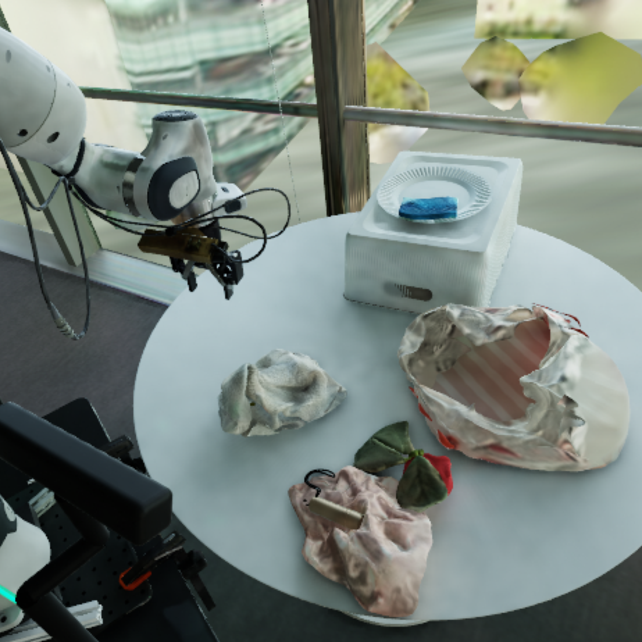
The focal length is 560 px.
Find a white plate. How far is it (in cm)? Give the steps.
Location: (392, 189)
Endpoints: (376, 194), (492, 194)
Apparent span = 492 - 376 = 116 px
Physical span ≈ 22.6 cm
Depth = focal length * physical span / apparent span = 560 * 22.6 / 116 = 109.1 cm
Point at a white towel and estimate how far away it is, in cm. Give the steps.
Location: (291, 377)
Endpoints: (221, 421), (323, 370)
Apparent span = sqrt((323 - 221)^2 + (421 - 370)^2) = 114 px
Physical span ≈ 20.0 cm
Depth = focal length * physical span / apparent span = 560 * 20.0 / 114 = 98.2 cm
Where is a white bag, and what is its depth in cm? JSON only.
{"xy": [471, 399], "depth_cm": 97.5}
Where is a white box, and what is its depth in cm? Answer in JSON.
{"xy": [407, 249], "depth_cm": 106.8}
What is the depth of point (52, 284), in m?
2.808
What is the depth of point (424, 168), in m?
1.231
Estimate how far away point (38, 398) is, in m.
2.240
